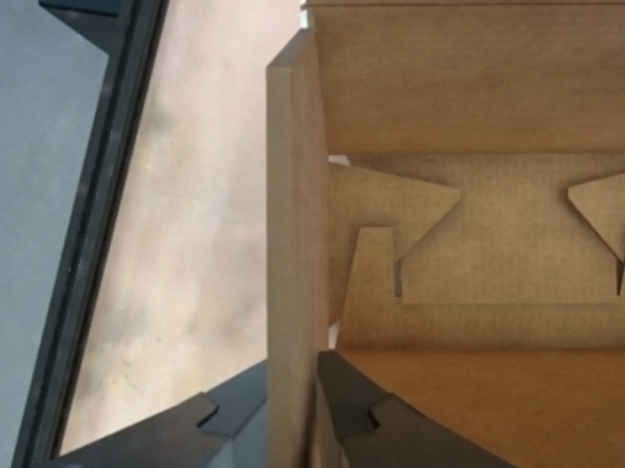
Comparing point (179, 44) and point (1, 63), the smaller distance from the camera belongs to point (179, 44).
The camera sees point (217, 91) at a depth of 34 cm.
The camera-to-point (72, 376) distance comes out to 34 cm.
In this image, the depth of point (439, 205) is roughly 28 cm.
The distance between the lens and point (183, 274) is 34 cm.
